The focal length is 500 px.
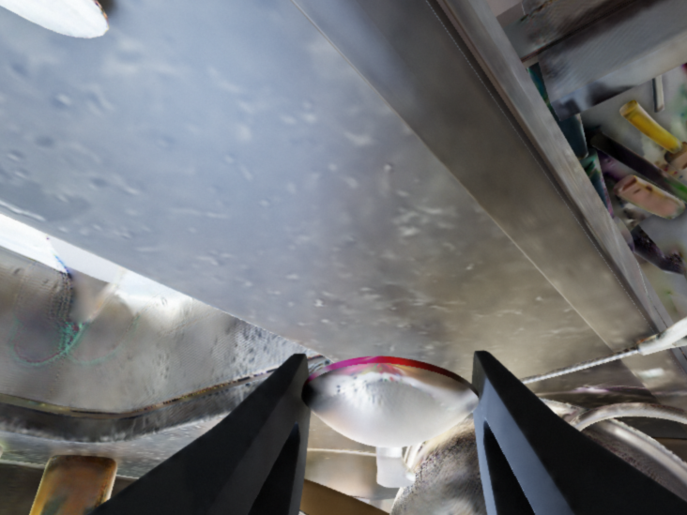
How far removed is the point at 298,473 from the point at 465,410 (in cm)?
3.6

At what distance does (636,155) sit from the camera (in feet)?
1.213

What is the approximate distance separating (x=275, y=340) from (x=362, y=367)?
0.924ft

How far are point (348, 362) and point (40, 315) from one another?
43.5cm

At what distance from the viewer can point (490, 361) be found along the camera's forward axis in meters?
0.099

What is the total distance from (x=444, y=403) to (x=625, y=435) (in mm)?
231

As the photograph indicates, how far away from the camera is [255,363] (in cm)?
35.8

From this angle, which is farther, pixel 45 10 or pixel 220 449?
pixel 45 10

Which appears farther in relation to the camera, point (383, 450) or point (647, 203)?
point (647, 203)

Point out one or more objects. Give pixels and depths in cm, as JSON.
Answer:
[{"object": "shiny spoon", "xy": [389, 394], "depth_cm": 8.4}, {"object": "pinkish rounded block", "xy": [641, 199], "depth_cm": 41.4}]

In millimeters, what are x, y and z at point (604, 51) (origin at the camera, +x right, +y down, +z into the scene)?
(133, -105, 235)

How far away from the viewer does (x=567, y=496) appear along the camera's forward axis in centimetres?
5.6

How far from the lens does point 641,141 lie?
1.236ft

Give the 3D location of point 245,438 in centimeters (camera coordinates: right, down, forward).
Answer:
(-1.4, 2.6, 7.5)

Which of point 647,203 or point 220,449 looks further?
point 647,203

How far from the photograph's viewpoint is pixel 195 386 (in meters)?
0.394

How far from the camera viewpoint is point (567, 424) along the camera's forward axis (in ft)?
0.237

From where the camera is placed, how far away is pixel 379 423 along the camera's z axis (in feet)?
0.301
